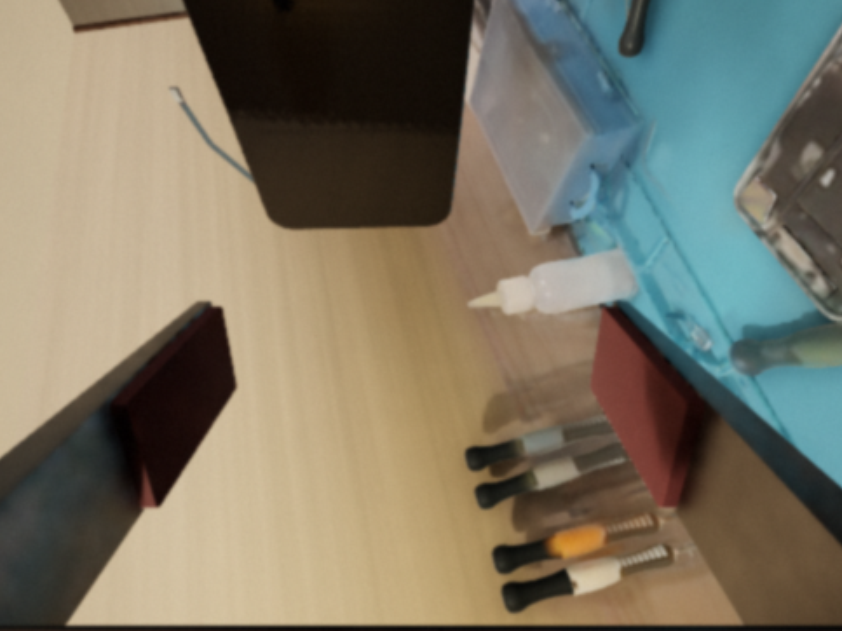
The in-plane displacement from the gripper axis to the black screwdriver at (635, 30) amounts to 121 mm right and 92 mm up.
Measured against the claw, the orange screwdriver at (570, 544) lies right.
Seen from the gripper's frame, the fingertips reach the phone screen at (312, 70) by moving 31 mm left, 65 mm up and 55 mm forward.
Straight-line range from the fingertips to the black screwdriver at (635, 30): 255 mm.
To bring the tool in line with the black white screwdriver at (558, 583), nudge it right.
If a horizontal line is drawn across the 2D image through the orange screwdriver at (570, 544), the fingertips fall above it.
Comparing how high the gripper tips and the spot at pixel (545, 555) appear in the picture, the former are higher.
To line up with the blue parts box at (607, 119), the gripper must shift right.
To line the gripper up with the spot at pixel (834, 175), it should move 157 mm right and 31 mm up.
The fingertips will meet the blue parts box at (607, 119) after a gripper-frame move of 117 mm right, 45 mm up and 216 mm forward.
